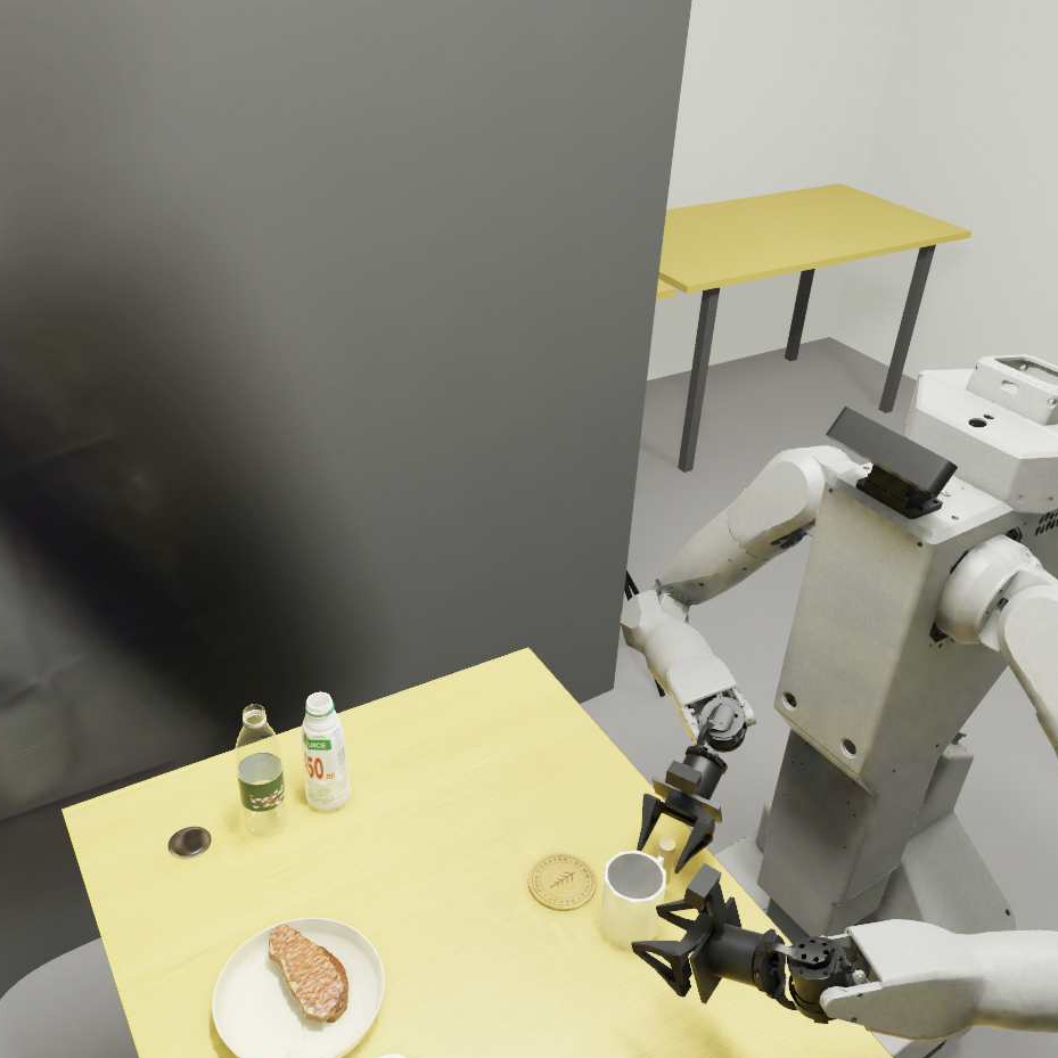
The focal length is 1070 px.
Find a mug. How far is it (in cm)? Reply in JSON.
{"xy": [646, 878], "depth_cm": 146.9}
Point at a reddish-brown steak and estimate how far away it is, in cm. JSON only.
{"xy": [321, 997], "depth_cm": 133.0}
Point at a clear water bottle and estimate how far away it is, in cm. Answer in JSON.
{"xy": [268, 756], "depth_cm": 148.1}
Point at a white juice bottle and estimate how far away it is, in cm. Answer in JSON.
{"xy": [325, 769], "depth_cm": 156.9}
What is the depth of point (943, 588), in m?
1.414
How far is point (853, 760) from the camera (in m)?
1.572
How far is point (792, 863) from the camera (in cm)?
186.9
